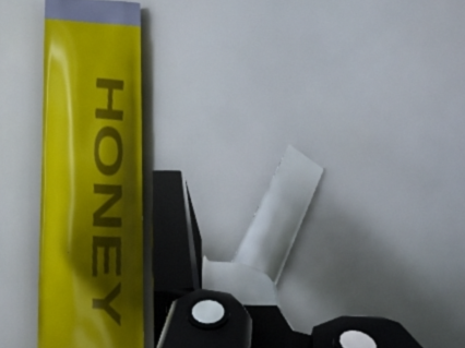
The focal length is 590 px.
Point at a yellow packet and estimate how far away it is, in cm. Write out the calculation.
Position in the image: (82, 79)
Opposite edges: (41, 182), (141, 182)
Span in pixels = 141 − 41 = 100 px
Real span ≈ 2.7 cm
Distance from the camera = focal length × real span ÷ span in pixels = 590 × 2.7 ÷ 100 = 15.9 cm
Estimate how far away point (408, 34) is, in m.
0.163
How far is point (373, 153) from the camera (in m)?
0.161
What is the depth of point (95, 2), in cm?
16.2
